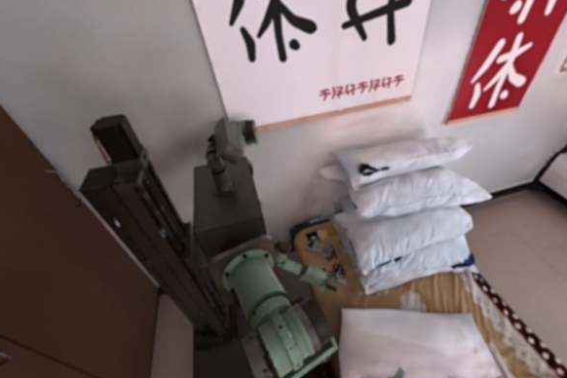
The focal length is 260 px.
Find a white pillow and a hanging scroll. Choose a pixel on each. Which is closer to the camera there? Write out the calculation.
White pillow: at (387, 162), depth ≈ 122.2 cm
Hanging scroll: at (316, 18), depth ≈ 95.7 cm
Compare the depths: 95.7 < 122.2
Closer: hanging scroll
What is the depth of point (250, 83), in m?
1.035
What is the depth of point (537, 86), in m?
1.557
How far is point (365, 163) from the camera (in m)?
1.233
